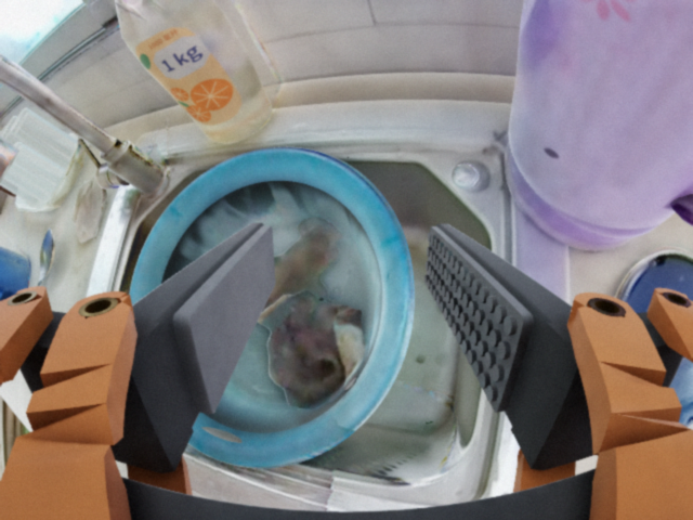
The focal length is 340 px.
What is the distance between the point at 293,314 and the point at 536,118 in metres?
0.296

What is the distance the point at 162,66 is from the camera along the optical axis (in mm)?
242

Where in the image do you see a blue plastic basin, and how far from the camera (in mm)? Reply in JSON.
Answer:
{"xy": [367, 273], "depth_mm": 365}

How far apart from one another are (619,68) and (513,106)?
11.7cm

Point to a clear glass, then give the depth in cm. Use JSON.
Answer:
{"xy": [60, 146], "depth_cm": 42.1}

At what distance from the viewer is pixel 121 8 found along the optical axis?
0.184m

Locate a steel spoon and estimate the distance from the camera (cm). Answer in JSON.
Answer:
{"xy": [50, 244], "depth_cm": 40.0}

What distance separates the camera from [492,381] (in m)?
0.056

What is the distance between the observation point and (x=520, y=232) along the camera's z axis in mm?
254

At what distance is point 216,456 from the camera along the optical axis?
0.258 m

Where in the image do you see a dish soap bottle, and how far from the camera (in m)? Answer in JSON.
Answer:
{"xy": [206, 54], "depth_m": 0.246}

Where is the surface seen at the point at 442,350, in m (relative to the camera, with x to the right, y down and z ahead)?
(0.125, 0.118, 0.415)

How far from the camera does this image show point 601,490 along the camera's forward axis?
0.048 feet

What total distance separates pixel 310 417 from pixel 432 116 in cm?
31.3

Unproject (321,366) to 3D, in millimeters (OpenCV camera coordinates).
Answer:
(-27, 111, 338)

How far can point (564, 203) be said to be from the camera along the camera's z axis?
0.192 metres

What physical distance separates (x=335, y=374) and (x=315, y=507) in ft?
0.451

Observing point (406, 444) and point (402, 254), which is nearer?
point (402, 254)

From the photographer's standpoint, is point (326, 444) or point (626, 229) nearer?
point (626, 229)

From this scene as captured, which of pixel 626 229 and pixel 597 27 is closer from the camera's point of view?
pixel 597 27

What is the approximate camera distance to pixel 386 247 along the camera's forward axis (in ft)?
0.917

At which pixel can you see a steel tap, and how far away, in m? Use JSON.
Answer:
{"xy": [129, 159], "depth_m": 0.323}
